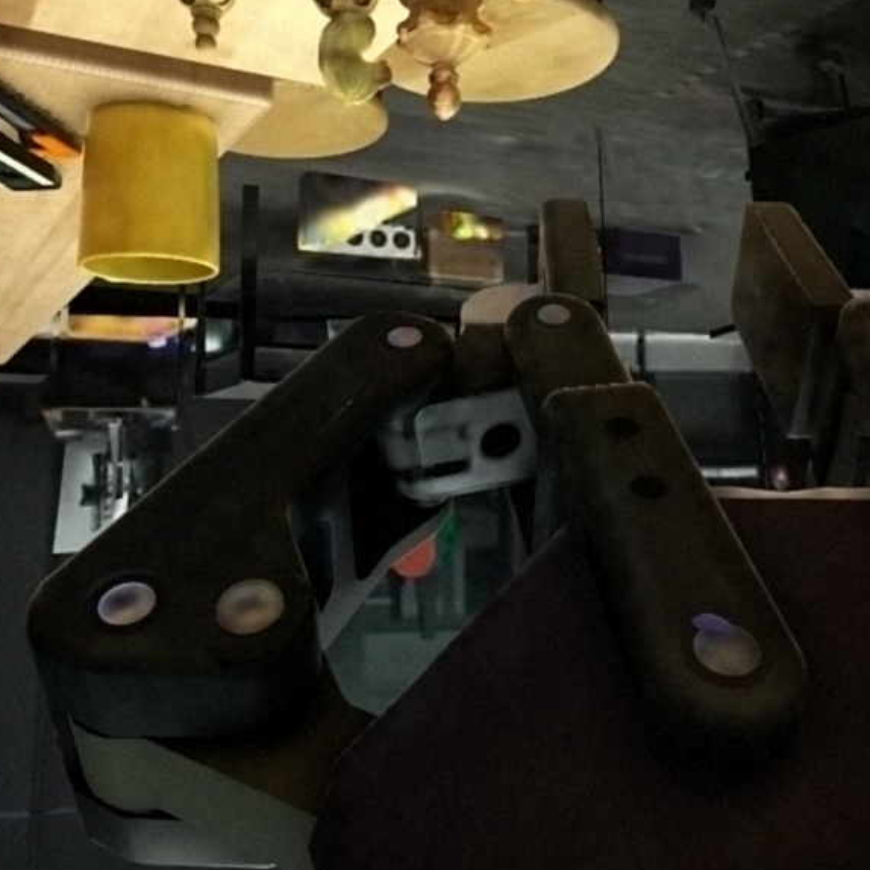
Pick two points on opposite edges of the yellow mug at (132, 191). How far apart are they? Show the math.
Physical size ~ 8.3 cm
Opposite edges: (82, 191), (218, 191)
Size in the image = 218 - 82 = 136 px
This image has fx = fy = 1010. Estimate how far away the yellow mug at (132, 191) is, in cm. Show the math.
Depth = focal length * physical size / size in the image = 1010 * 8.3 / 136 = 61.6 cm
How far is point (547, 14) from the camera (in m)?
1.21
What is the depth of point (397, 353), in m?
0.12
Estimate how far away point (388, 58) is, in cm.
132.2
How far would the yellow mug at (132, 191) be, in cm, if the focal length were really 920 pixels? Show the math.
Depth = focal length * physical size / size in the image = 920 * 8.3 / 136 = 56.1 cm
